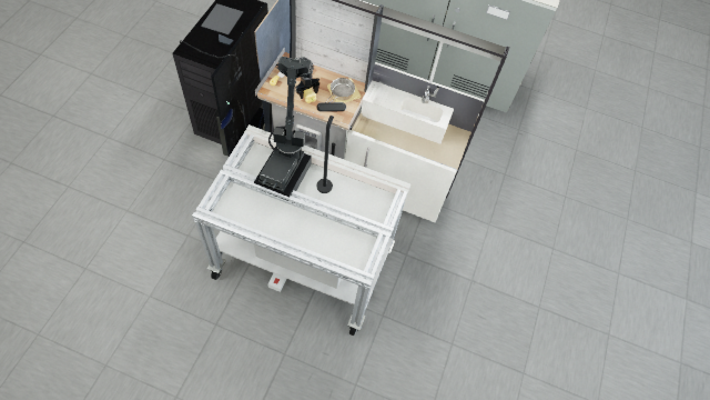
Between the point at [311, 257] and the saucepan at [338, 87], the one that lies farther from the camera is the saucepan at [338, 87].
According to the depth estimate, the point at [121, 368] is 2.17 m from the camera.
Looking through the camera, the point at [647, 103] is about 3.09 m away.
